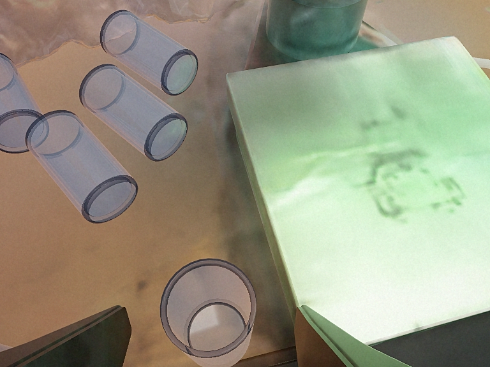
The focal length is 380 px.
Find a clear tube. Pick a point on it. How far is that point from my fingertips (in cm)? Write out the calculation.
Where the fingertips would meet: pixel (212, 317), depth ≈ 10.7 cm
Clear tube: pixel (206, 291), depth ≈ 15.2 cm
Forward = object depth - fingertip depth = 15.2 - 10.7 = 4.5 cm
Right of the fingertips ≈ -0.6 cm
Down from the fingertips ≈ 0.5 cm
Total distance = √(forward² + right² + down²) = √(4.5² + (-0.6)² + 0.5²) = 4.6 cm
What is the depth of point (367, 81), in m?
0.183
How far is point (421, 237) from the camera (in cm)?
14.3
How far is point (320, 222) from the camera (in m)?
0.146
